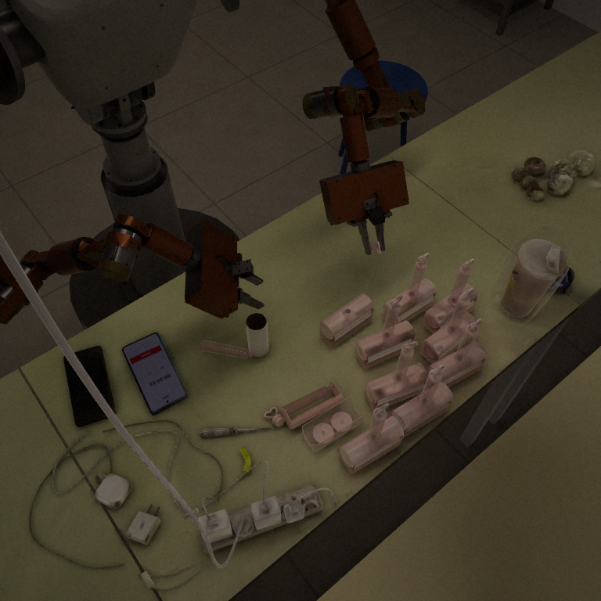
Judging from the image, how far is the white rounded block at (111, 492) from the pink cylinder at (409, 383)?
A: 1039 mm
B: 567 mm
B
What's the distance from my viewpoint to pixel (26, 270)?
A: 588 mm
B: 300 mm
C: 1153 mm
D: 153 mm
C
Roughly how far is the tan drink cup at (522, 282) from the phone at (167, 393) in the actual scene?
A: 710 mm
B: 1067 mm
A
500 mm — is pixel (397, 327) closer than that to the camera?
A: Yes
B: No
B
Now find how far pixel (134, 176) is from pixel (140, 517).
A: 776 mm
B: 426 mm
A
